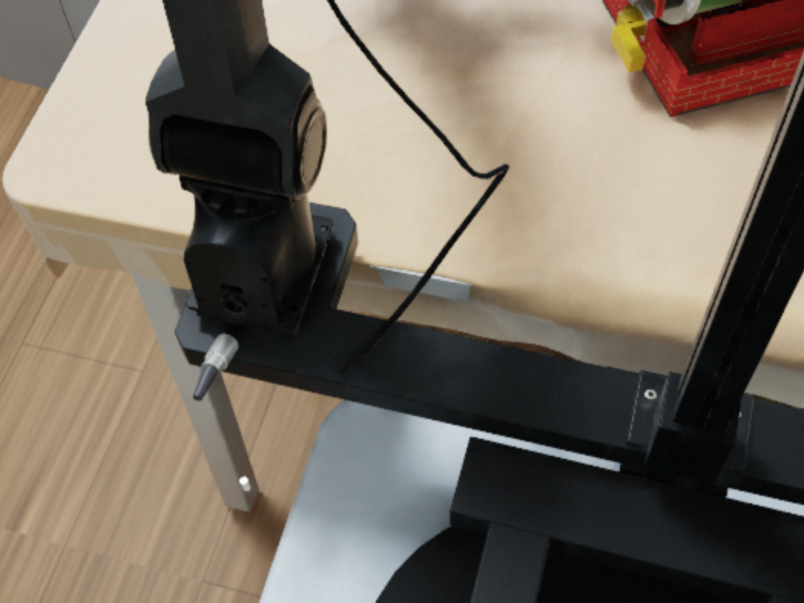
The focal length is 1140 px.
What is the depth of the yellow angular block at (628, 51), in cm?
95.4
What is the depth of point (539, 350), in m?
1.674
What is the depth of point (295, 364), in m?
0.769
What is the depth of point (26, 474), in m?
1.611
